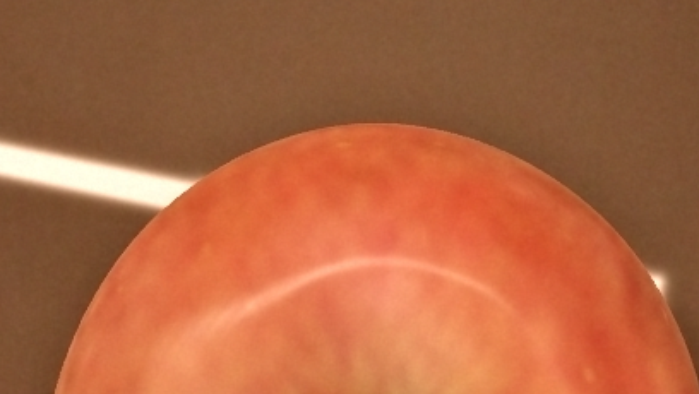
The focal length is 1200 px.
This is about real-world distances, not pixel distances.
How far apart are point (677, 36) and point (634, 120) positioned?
0.016 meters

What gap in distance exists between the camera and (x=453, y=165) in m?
0.125

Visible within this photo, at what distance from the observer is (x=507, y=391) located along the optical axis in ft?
0.391

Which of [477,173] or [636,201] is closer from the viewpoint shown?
[477,173]

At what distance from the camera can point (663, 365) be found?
0.125m

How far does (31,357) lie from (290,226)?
0.085 meters

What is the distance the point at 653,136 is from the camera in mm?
193

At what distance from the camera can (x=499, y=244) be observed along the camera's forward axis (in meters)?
0.120

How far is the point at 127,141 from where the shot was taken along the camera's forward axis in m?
0.195

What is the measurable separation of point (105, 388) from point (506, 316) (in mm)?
41

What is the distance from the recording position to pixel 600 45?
0.196 meters

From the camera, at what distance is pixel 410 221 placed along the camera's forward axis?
12.0cm

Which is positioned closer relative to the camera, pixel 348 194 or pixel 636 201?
pixel 348 194

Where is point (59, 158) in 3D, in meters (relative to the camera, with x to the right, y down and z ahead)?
(-0.047, -0.006, 0.195)

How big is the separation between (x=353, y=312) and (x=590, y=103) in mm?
89

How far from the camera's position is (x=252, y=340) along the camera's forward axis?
0.118 metres

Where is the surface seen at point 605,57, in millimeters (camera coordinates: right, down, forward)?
(42, -23, 196)

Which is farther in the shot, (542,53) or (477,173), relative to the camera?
(542,53)

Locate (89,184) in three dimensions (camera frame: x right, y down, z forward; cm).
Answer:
(-4.2, -0.2, 19.4)
